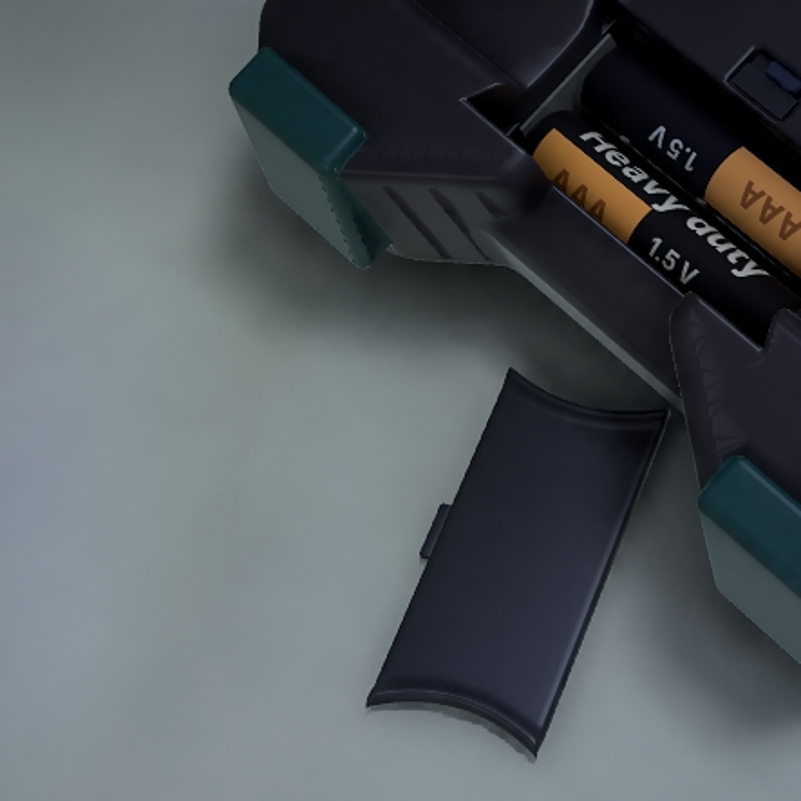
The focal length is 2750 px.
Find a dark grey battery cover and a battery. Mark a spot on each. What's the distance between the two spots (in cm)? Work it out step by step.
Dark grey battery cover: at (518, 487), depth ~ 34.8 cm
Battery: at (621, 84), depth ~ 34.4 cm
Difference in the image plane ~ 5.2 cm
Depth difference = 34.8 - 34.4 = 0.4 cm
Total distance = sqrt(difference in the image plane**2 + depth difference**2) = sqrt(5.2**2 + 0.4**2) = 5.2 cm
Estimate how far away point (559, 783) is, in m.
0.329
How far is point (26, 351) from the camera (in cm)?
36.7
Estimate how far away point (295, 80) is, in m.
0.345
